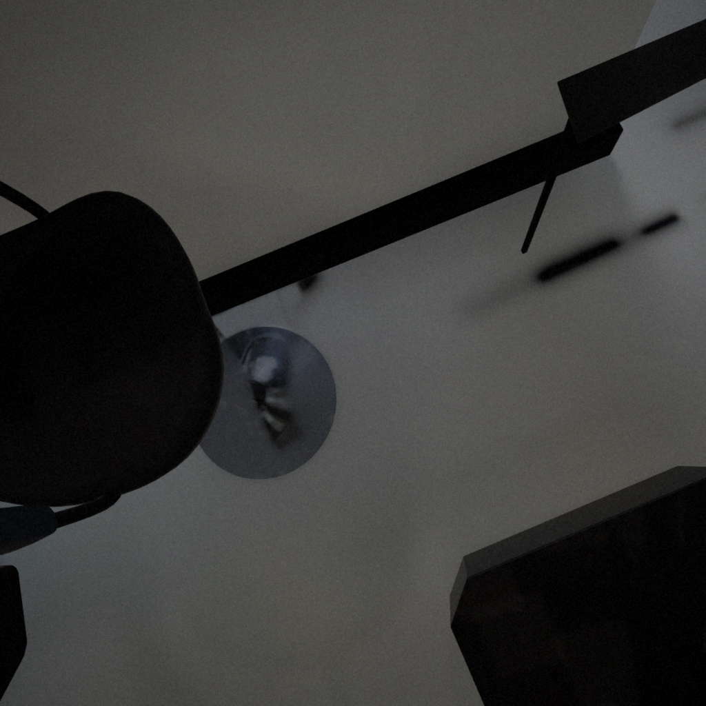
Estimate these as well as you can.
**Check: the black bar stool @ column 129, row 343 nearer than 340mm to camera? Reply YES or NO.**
NO

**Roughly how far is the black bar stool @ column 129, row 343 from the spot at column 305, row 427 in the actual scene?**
around 655mm

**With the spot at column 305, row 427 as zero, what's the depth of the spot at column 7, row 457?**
around -619mm

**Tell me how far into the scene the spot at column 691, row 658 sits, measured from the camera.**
around 824mm

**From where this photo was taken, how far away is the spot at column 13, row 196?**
around 639mm

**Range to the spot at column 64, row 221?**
around 670mm

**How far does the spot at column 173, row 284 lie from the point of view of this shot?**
around 623mm

